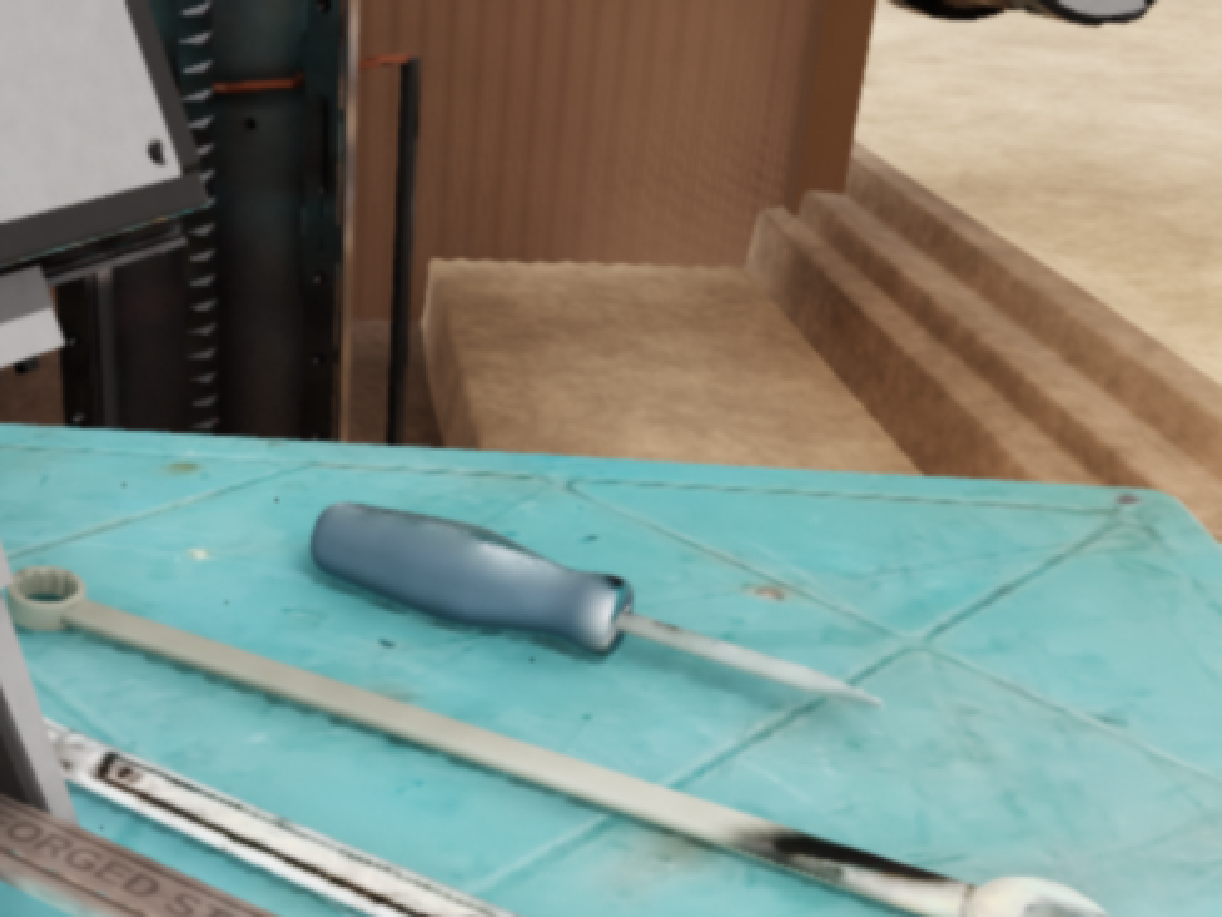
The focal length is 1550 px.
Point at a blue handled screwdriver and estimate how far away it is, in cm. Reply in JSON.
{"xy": [504, 580], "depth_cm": 38.8}
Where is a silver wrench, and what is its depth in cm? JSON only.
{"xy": [1002, 910], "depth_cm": 29.9}
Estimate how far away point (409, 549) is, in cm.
39.7
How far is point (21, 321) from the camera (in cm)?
23.5
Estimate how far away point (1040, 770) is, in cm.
35.5
